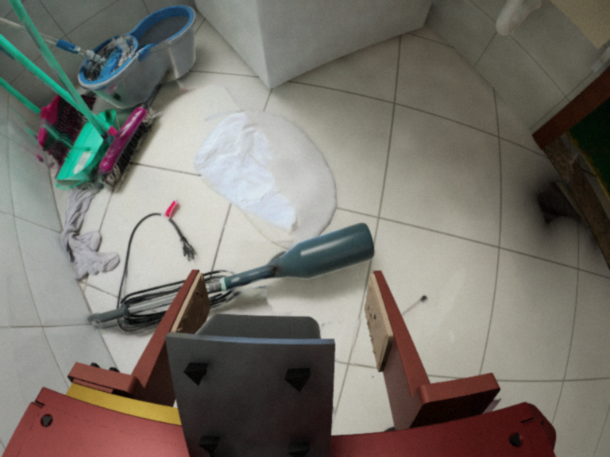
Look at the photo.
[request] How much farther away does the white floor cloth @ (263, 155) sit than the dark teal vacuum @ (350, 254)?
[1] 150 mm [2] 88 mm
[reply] 1
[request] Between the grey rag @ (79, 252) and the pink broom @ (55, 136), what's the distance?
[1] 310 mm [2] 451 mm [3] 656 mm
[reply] 2
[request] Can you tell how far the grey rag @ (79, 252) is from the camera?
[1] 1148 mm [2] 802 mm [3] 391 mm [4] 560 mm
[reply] 2
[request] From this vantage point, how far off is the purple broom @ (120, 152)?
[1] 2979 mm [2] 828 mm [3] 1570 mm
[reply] 2
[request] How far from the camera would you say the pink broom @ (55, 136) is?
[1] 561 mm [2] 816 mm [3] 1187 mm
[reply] 2
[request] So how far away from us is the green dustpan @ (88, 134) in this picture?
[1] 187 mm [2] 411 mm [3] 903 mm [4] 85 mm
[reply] 3
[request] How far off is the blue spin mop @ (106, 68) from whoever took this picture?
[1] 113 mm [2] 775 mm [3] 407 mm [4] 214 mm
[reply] 2
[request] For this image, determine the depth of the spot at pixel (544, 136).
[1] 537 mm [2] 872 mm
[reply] 2
